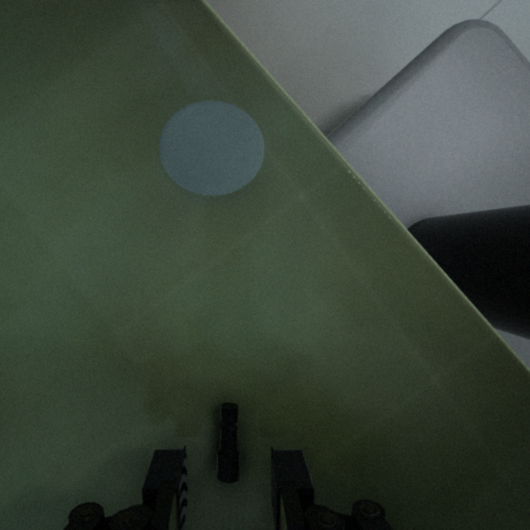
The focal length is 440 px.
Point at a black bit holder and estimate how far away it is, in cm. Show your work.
Location: (225, 461)
Edge pixels: (227, 482), (230, 402)
Apparent size = √((230 - 227)² + (482 - 402)²) = 80 px
Real size ≈ 2.5 cm
Distance = focal length · real size / apparent size = 440 · 2.5 / 80 = 13.8 cm
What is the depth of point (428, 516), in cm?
14.9
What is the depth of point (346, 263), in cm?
14.5
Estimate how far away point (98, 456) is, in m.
0.148
